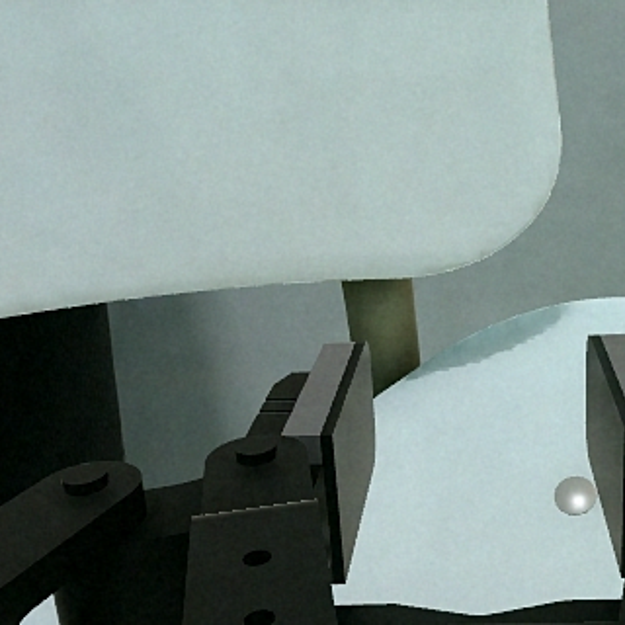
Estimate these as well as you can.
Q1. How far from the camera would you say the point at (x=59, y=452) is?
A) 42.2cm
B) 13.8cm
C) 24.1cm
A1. A

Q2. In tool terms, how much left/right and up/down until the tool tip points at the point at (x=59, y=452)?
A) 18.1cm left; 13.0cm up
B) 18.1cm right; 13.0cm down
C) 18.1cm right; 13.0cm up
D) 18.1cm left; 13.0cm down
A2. D

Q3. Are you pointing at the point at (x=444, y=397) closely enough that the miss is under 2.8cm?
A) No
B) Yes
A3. A

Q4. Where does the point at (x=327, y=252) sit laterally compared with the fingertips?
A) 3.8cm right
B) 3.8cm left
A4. B

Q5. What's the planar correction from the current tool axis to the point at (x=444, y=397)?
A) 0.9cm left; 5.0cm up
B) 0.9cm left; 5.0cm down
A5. B

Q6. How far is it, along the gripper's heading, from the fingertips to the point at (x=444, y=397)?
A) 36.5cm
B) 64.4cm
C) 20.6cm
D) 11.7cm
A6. D

